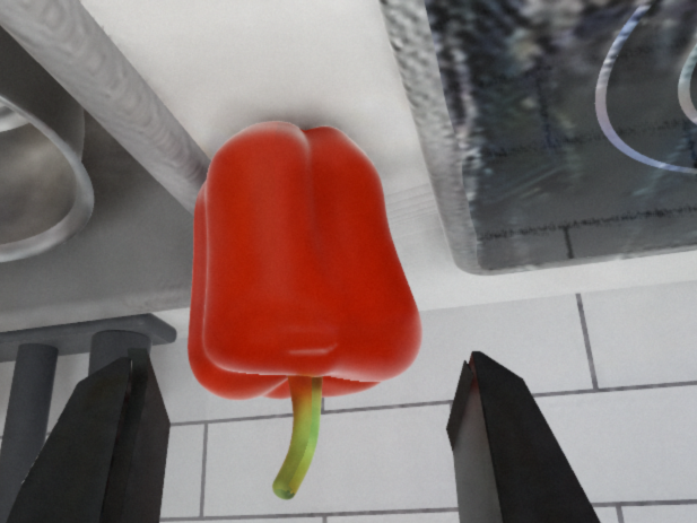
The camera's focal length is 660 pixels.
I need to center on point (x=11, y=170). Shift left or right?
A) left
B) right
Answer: A
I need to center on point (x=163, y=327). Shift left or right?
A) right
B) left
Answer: B
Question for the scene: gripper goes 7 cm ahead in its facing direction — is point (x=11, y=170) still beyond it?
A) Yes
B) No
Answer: A
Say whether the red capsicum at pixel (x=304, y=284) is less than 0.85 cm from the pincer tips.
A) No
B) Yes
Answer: A
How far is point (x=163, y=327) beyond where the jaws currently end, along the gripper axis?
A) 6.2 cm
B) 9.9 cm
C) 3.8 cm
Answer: B
